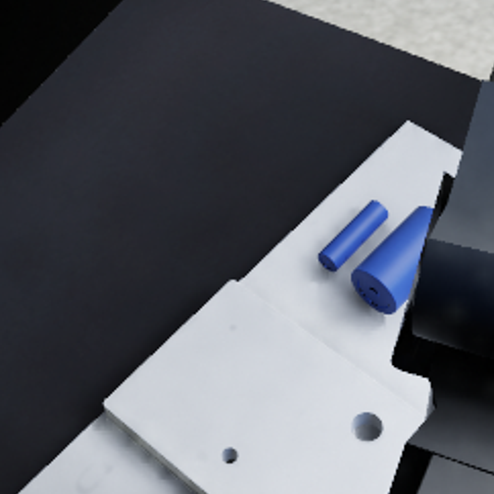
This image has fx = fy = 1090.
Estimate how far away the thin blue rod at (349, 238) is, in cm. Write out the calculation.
Physical size ≈ 5.2 cm
Endpoints: (322, 266), (383, 205)
Apparent size = √((383 − 322)² + (266 − 205)²) = 86 px
Distance from the camera = focal length × physical size / apparent size = 1090 × 5.2 / 86 = 65.9 cm
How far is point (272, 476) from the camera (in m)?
0.559
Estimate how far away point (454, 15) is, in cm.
196.0
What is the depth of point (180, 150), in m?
0.715
